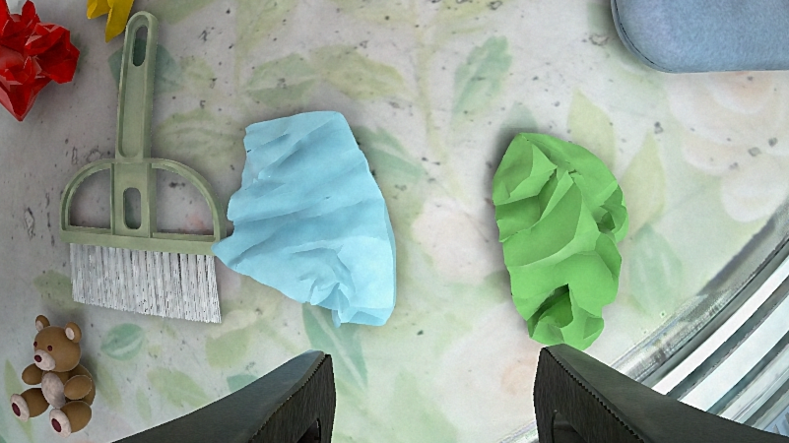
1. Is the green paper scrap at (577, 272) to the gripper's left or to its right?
right
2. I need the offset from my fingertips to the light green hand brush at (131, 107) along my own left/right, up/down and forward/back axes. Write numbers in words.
fifteen centimetres left; four centimetres up; fourteen centimetres forward
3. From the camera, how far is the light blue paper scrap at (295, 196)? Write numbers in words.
twenty centimetres
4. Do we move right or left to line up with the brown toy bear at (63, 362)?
left
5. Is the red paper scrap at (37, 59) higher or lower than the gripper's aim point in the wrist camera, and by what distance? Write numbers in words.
seven centimetres up
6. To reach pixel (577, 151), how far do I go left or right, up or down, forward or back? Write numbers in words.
six centimetres right; two centimetres up; thirteen centimetres forward
